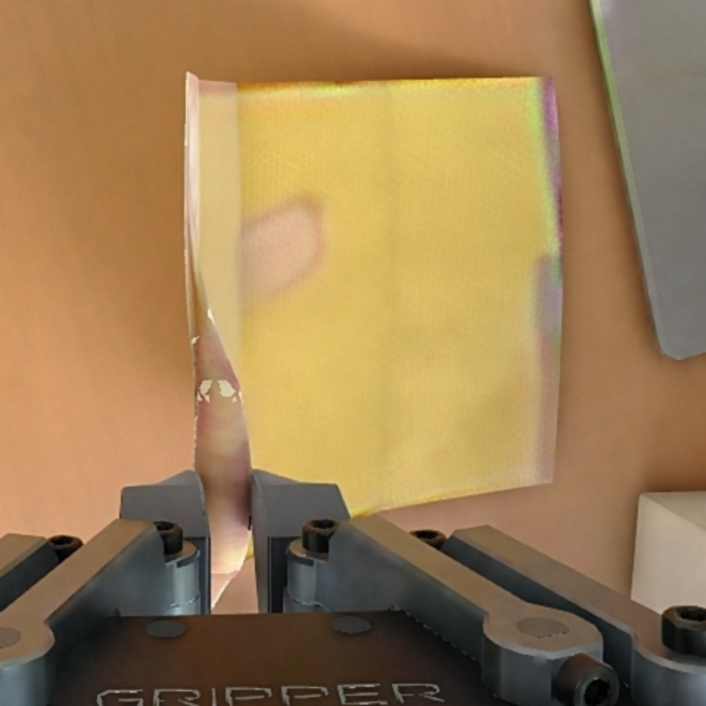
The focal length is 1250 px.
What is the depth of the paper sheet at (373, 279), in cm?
42.1
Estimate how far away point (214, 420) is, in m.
0.219
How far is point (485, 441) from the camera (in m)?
0.437
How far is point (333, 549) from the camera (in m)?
0.152
